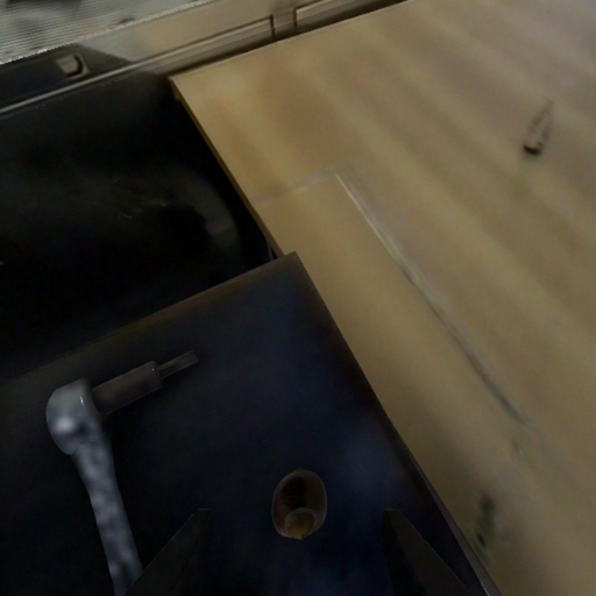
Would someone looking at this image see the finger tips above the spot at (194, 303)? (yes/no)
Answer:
no
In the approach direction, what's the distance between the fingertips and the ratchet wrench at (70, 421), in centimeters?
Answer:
~2.0 cm
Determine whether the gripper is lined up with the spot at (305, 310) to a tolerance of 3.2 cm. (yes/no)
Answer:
no
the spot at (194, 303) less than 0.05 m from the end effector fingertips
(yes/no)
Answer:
no
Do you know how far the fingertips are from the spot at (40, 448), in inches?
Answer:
~4.5 in
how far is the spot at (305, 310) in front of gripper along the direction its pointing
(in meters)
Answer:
~0.066 m
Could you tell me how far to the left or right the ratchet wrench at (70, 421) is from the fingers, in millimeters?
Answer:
80 mm left
